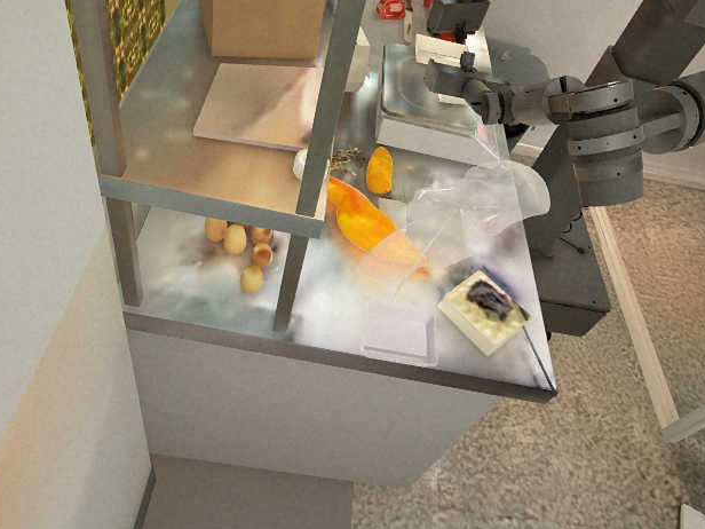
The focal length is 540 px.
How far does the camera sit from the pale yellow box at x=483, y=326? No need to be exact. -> About 1.0 m.
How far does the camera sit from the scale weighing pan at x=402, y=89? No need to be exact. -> About 1.3 m.
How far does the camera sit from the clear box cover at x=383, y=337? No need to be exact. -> About 1.0 m.
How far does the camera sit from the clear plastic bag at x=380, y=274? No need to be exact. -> About 1.0 m.
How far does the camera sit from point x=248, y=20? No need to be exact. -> About 0.9 m.
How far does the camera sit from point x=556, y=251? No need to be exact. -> About 1.8 m.
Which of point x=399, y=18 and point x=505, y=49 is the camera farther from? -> The farther one is point x=505, y=49.
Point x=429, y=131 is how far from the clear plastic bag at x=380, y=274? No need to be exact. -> I'd say 0.4 m.
